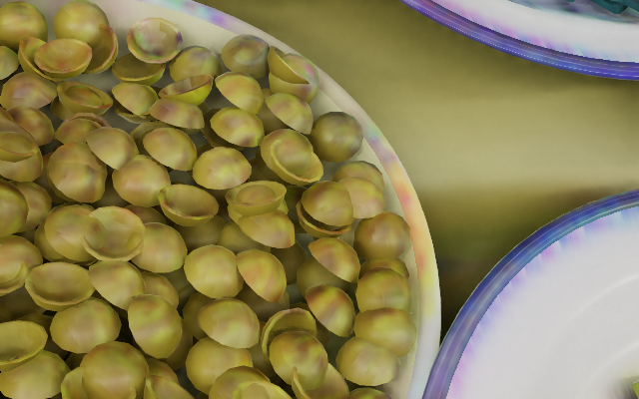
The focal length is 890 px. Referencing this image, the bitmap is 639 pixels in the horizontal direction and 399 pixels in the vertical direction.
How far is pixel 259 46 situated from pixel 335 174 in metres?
0.044

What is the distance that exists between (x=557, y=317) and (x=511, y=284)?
0.016m

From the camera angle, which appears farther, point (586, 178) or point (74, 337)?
point (586, 178)

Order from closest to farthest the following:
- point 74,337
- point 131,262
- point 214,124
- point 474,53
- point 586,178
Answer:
point 74,337, point 131,262, point 214,124, point 586,178, point 474,53

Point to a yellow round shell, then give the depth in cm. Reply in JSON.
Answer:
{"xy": [153, 38], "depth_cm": 26.8}

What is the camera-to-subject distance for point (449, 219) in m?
0.274

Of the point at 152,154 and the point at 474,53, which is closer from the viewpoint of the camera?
the point at 152,154

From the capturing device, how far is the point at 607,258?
0.253 m

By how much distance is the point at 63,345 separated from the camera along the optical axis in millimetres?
204

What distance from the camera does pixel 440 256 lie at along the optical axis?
0.872 ft

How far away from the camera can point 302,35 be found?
302 mm

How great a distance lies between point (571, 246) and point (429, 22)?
106 mm

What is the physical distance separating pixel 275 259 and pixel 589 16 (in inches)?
5.43

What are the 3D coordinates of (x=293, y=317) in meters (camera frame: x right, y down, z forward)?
(-0.007, 0.030, 0.224)

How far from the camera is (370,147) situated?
0.256m

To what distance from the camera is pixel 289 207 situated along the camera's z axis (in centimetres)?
24.5

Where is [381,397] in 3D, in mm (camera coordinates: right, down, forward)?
(15, 48, 215)

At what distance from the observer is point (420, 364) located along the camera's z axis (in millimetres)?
222
